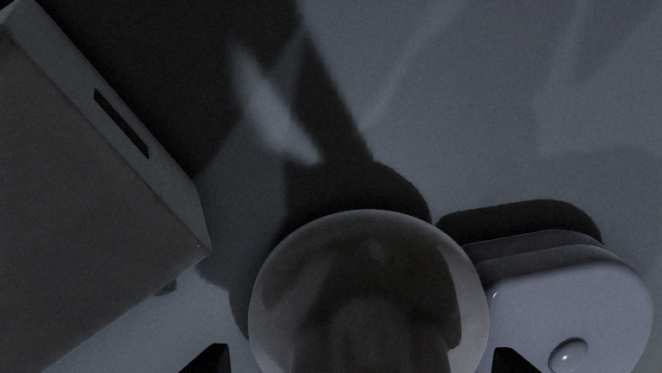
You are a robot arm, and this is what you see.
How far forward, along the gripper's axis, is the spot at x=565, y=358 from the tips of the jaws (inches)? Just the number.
1.1
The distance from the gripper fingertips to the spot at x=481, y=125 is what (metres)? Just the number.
0.057
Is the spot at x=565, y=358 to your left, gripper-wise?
no
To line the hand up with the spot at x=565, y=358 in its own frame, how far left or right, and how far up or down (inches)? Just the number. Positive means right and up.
[1.9, -0.8]
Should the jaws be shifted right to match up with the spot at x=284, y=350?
no
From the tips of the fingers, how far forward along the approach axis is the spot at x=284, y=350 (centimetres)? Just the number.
0.8
